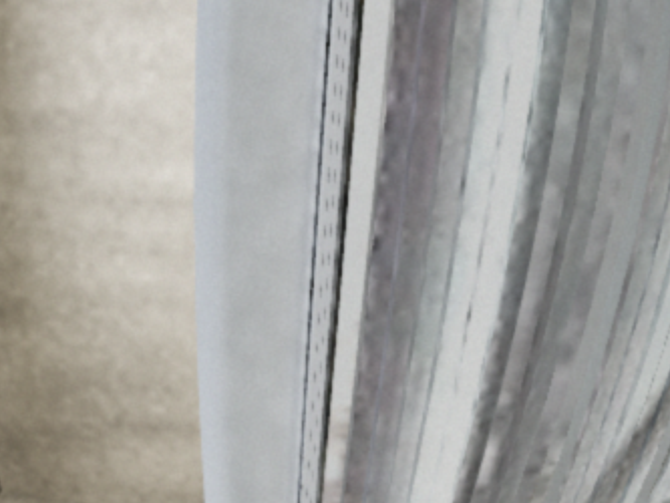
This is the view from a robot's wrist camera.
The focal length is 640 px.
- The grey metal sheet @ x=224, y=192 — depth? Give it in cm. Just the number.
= 2.3
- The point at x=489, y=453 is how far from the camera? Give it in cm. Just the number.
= 13.8
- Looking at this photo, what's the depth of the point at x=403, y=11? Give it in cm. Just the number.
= 10.3
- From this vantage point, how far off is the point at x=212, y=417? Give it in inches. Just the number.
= 1.1
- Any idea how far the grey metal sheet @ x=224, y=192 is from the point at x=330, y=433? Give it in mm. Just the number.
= 120
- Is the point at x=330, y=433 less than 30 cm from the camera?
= Yes
